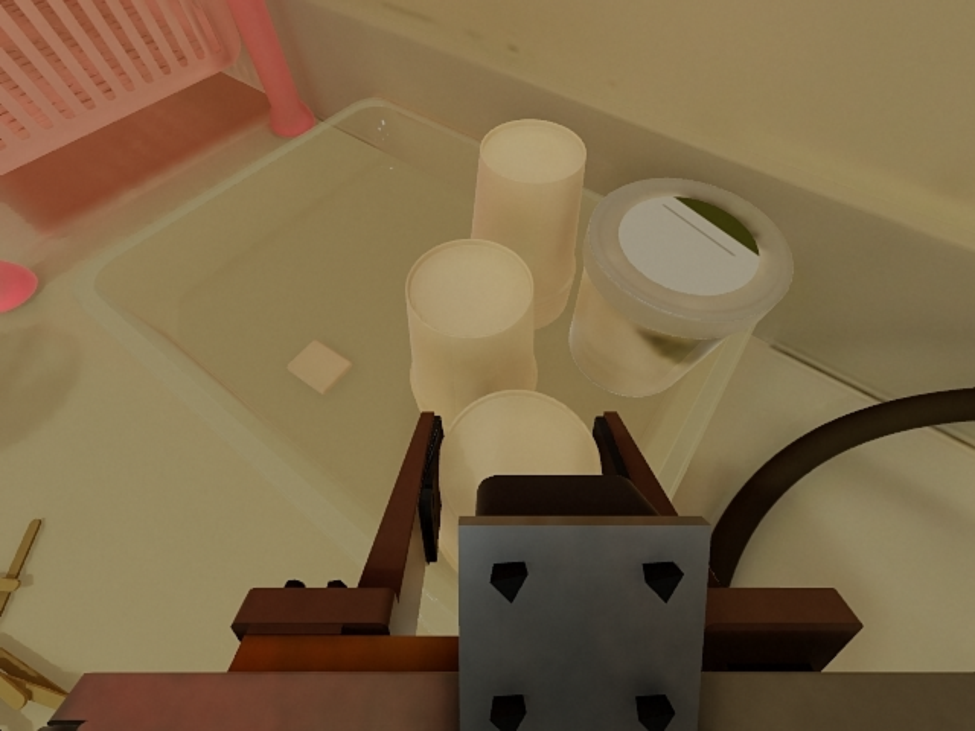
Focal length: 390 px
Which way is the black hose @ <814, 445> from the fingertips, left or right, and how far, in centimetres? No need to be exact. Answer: right by 14 centimetres
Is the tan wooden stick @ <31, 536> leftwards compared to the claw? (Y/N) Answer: Y
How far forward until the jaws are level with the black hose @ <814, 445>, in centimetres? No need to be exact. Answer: about 4 centimetres
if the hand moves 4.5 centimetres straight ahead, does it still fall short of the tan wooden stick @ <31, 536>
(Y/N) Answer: N
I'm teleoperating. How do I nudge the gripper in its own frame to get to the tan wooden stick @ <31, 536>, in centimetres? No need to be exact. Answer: left by 24 centimetres; down by 9 centimetres; forward by 3 centimetres
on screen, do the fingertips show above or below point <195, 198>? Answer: below
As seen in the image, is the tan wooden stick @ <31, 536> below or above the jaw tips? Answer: below
